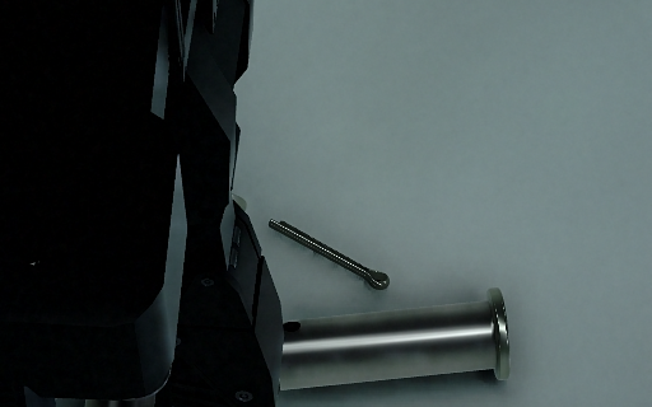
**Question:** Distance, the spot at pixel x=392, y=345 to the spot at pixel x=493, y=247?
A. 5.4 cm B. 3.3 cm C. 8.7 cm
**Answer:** A

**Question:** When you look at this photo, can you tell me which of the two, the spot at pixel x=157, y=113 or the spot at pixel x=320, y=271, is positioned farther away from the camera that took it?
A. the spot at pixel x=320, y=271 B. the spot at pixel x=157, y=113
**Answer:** A

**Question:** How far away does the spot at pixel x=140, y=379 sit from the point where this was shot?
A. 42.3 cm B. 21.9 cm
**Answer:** A

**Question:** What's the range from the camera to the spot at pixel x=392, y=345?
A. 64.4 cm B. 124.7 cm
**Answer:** A

